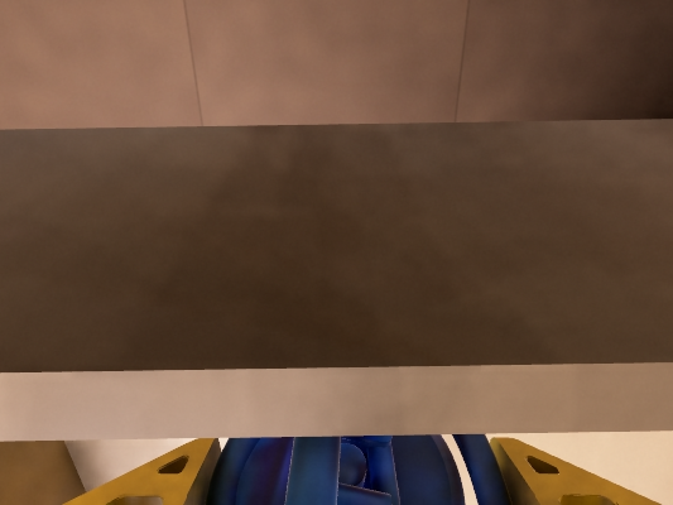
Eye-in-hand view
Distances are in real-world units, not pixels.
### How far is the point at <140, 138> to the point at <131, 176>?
Roughly 33 mm.

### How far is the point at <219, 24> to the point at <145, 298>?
Roughly 699 mm.

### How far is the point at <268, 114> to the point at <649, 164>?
Roughly 669 mm.

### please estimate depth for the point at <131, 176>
About 98 mm.

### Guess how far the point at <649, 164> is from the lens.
It's roughly 102 mm from the lens.

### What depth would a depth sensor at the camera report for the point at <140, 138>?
126 mm or so.

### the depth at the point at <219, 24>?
Roughly 655 mm from the viewpoint.

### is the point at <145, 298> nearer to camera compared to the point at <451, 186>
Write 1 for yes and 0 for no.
1

